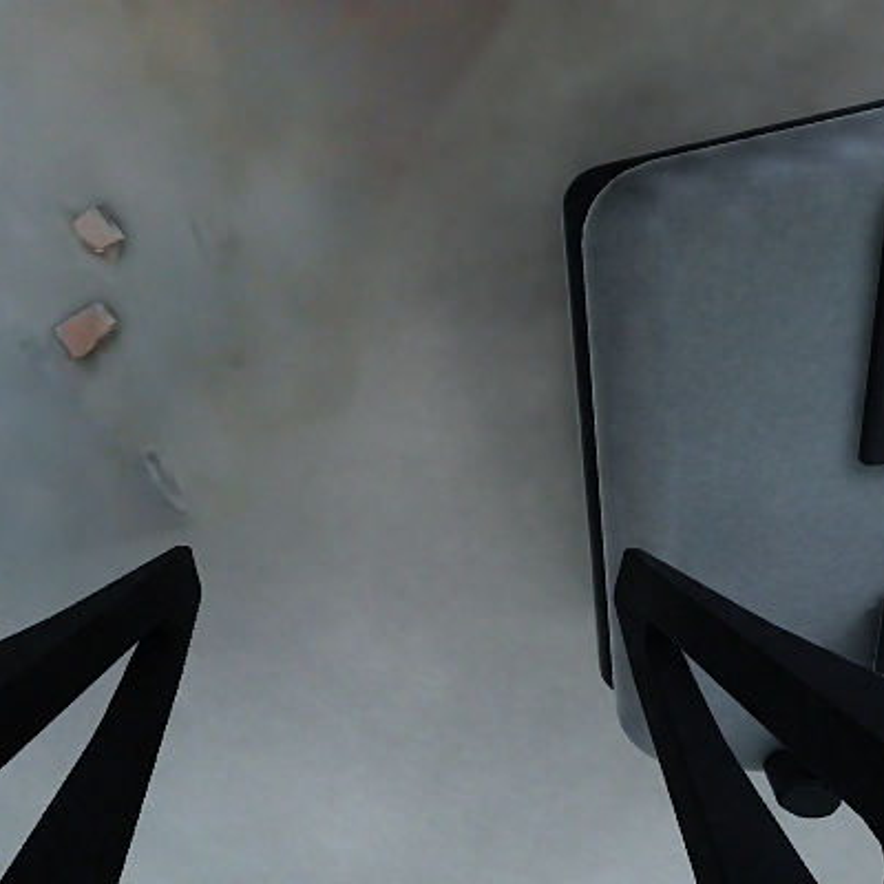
From fingertips to point (x=845, y=370), what's the distance?
Answer:
About 12.5 in.
Determine the left-right offset of point (x=633, y=489) from the fingertips.
Answer:
Right 6.1 in.
How far does the hand need to go straight ahead to be even with point (x=633, y=489)?
Answer:
About 8.5 in.
